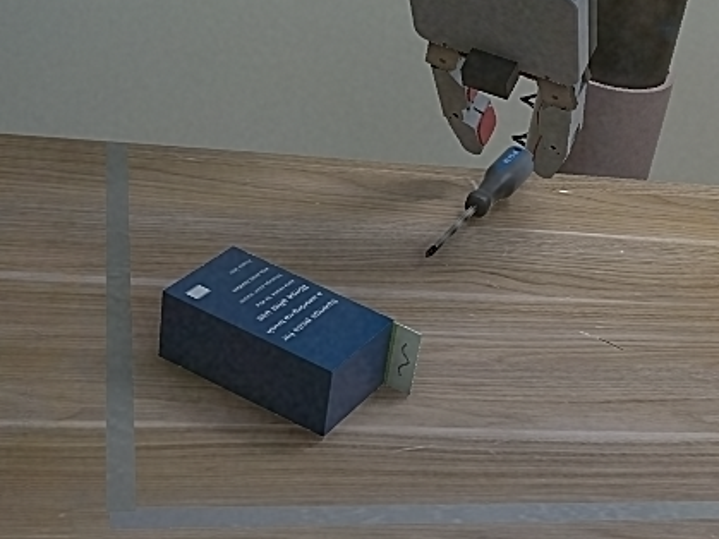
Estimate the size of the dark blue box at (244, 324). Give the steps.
Real size ≈ 16.4 cm
Endpoints: (167, 288), (378, 387)
Size in the image = √((378 − 167)² + (387 − 288)²) = 233 px
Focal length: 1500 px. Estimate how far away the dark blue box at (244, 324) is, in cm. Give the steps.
Distance = focal length × real size ÷ size in the image = 1500 × 16.4 ÷ 233 = 105.6 cm
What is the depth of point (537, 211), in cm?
137.1
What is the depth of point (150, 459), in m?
0.98
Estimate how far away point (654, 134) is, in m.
1.79
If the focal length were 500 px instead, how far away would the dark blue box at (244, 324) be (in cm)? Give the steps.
Distance = focal length × real size ÷ size in the image = 500 × 16.4 ÷ 233 = 35.2 cm
